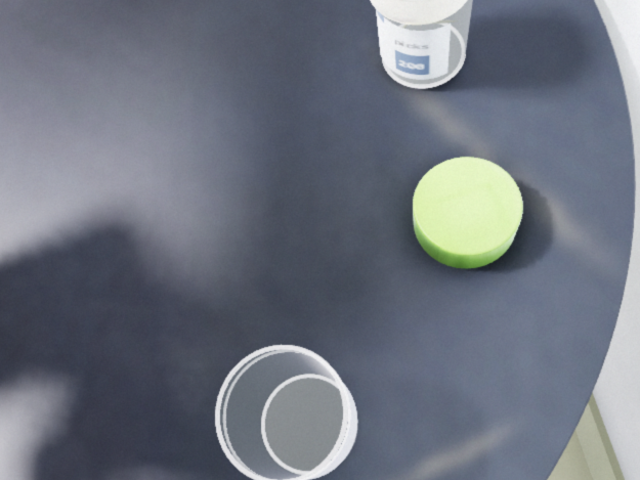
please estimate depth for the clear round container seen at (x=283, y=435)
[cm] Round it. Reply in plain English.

It's about 29 cm away.

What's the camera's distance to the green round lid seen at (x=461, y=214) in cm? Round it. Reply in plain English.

Around 29 cm.

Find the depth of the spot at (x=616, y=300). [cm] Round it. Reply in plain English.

29 cm from the camera.

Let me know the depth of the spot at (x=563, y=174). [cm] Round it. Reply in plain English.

31 cm from the camera.

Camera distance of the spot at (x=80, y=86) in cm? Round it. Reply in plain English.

Roughly 37 cm from the viewpoint.

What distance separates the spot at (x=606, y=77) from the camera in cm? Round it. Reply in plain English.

About 32 cm from the camera.

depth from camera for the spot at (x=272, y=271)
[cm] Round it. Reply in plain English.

The spot at (x=272, y=271) sits about 32 cm away.

